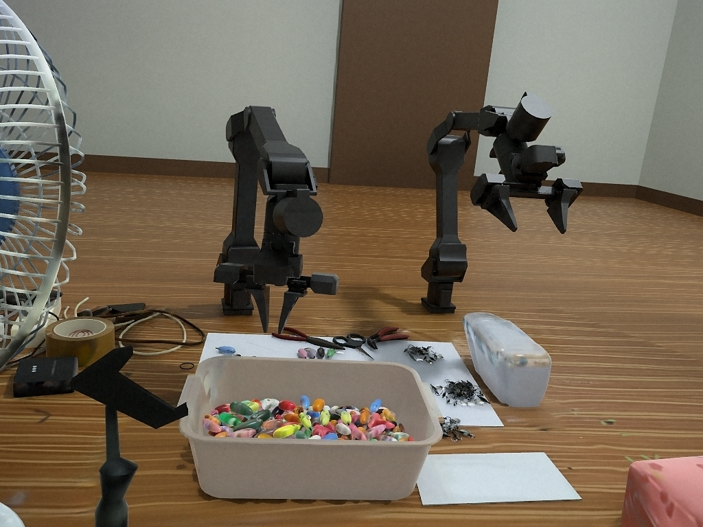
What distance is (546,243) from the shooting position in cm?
219.6

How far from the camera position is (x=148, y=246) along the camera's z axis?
1.714 meters

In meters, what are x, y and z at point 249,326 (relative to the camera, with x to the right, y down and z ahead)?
(-0.204, 0.127, 1.211)

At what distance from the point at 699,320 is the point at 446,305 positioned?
659 mm

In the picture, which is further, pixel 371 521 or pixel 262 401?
pixel 262 401

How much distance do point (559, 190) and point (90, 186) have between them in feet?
6.690

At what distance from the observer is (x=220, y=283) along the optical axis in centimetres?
145.2

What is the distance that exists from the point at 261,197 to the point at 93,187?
2.242ft

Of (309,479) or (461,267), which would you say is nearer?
(309,479)

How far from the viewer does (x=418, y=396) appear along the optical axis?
81.4 cm

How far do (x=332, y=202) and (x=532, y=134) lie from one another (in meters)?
1.660

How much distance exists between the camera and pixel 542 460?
0.839m

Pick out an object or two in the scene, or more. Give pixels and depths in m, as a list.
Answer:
- white rectangular sheet (504, 474): 0.798 m
- small black box (61, 374): 0.912 m
- white desk fan (9, 219): 0.558 m
- black stand (110, 512): 0.435 m

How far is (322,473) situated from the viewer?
702 millimetres

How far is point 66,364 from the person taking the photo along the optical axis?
94.5cm

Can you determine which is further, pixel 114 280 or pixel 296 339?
pixel 114 280

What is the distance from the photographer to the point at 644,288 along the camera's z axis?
68.39 inches

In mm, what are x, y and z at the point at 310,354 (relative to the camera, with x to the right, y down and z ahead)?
(-74, 164, 1091)
